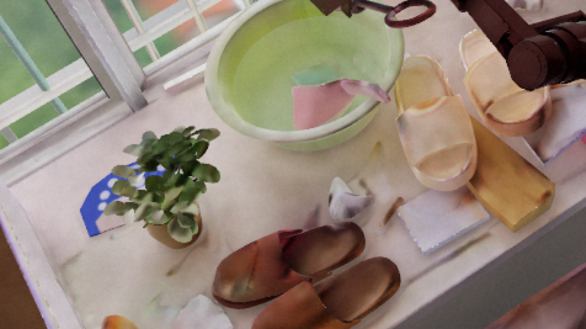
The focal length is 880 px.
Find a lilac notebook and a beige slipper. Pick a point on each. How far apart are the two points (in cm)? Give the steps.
Lilac notebook: pixel (424, 217), depth ≈ 145.4 cm
Beige slipper: pixel (431, 131), depth ≈ 144.2 cm
Offset in the image plane ≈ 14.3 cm
Depth offset = 145.4 - 144.2 = 1.2 cm
Distance = √(offset in the image plane² + depth offset²) = √(14.3² + 1.2²) = 14.4 cm
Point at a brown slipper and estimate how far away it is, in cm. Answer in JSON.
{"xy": [297, 319], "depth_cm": 134.3}
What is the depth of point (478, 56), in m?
1.59
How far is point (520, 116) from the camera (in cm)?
144.0
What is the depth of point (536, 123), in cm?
142.2
